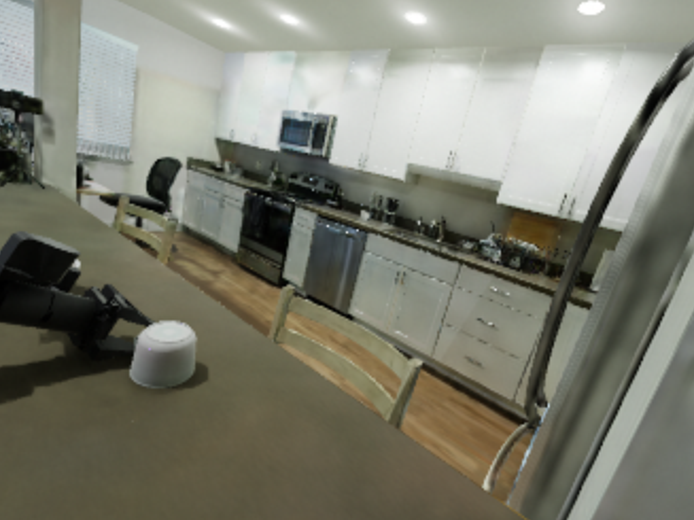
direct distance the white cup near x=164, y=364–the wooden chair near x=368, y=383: 47.8 cm
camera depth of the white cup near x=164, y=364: 52.1 cm
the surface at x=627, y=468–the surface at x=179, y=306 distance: 82.3 cm
